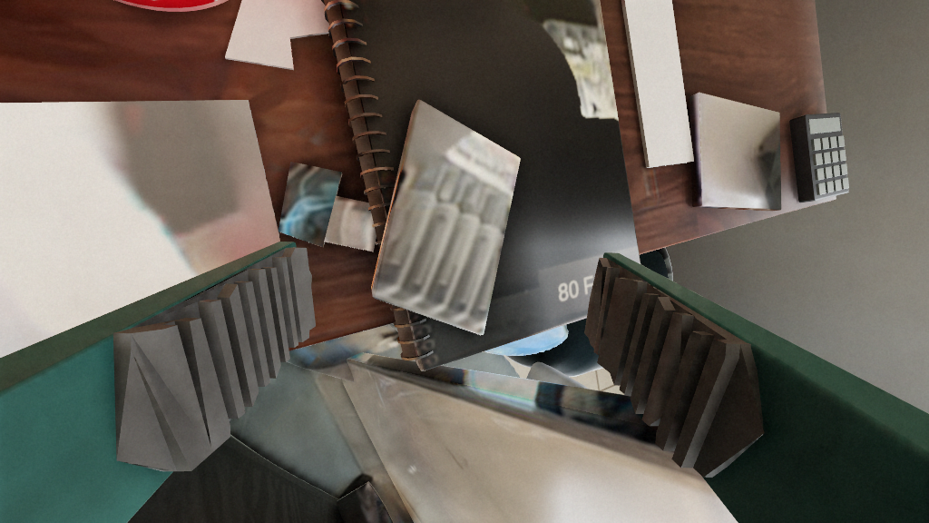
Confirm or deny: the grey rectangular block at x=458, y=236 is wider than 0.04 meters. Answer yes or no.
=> Yes.
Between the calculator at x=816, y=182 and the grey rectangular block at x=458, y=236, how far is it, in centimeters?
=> Roughly 38.8 centimeters.
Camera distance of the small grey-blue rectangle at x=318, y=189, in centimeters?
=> I'd say 14.9 centimeters.
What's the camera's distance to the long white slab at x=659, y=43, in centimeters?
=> It's about 23.8 centimeters away.
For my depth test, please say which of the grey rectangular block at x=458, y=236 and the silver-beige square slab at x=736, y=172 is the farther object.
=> The silver-beige square slab, I'd say.
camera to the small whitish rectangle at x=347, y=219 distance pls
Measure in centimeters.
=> The small whitish rectangle at x=347, y=219 sits about 14.9 centimeters away.
